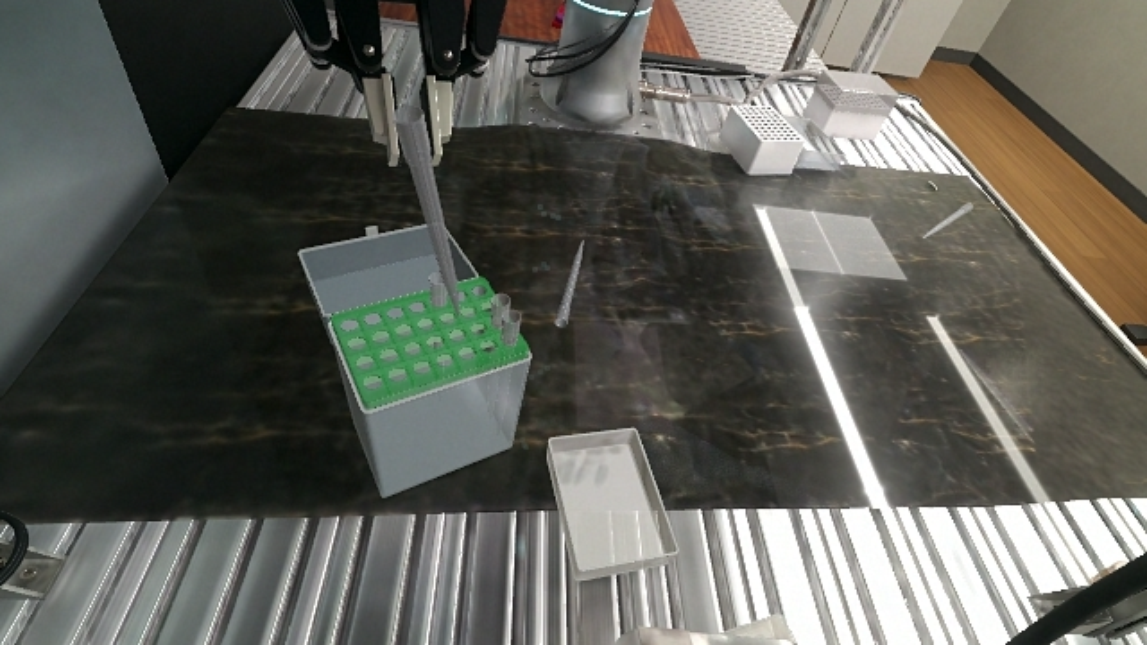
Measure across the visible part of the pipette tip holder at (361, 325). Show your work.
Actual span ≈ 21.5 cm
Endpoints: (388, 231), (468, 463)
Span in pixels = √((468 - 388)² + (463 - 231)²) = 245 px
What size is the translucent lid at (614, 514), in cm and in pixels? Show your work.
Actual span ≈ 11.9 cm
Endpoints: (596, 431), (627, 571)
Span in pixels = √((627 - 596)² + (571 - 431)²) = 143 px
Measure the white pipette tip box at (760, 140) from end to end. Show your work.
Actual span ≈ 18.5 cm
Endpoints: (720, 140), (833, 140)
Span in pixels = 833 - 720 = 113 px
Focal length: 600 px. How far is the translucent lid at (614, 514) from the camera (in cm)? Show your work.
Depth = focal length × actual span / span in pixels = 600 × 11.9 / 143 = 49.9 cm
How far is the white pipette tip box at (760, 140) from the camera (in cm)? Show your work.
Depth = focal length × actual span / span in pixels = 600 × 18.5 / 113 = 98.2 cm
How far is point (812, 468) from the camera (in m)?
0.56
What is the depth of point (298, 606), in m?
0.42
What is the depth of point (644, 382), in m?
0.60
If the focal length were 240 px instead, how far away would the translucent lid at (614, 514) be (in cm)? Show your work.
Depth = focal length × actual span / span in pixels = 240 × 11.9 / 143 = 20.0 cm
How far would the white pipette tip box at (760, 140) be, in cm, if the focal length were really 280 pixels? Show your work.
Depth = focal length × actual span / span in pixels = 280 × 18.5 / 113 = 45.8 cm
